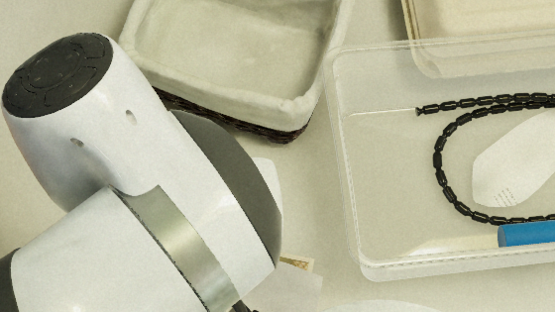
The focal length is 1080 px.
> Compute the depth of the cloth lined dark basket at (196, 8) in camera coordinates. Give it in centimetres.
around 106.4 cm
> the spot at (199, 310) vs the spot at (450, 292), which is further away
the spot at (450, 292)
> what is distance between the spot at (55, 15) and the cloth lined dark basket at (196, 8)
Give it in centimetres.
around 13.8 cm
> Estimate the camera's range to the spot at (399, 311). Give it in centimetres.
around 39.9 cm
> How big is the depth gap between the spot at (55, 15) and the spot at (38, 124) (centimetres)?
around 48.2 cm
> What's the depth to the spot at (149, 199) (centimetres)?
around 56.7 cm
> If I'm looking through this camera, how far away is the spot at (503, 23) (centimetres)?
around 99.6 cm
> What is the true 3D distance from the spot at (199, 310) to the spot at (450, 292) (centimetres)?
around 45.3 cm
